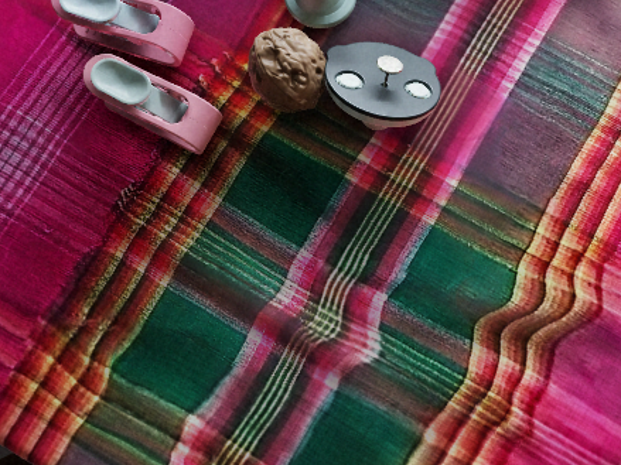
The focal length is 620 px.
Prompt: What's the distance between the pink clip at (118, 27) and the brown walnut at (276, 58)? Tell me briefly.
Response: 6.9 cm or so.

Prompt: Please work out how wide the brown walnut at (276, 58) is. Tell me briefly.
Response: About 2.9 cm across.

